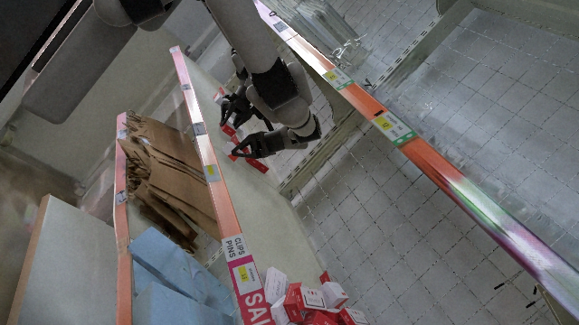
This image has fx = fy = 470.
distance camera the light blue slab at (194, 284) approximately 1.35 metres
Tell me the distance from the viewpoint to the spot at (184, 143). approximately 2.05 metres
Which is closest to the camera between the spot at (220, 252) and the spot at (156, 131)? the spot at (220, 252)
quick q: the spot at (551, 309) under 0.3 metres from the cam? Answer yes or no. no
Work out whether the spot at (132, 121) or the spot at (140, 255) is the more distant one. the spot at (132, 121)
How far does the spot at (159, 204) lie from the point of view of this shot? approximately 1.53 metres
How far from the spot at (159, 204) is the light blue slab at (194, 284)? approximately 0.32 metres
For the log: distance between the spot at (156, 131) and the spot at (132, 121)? approximately 0.11 metres
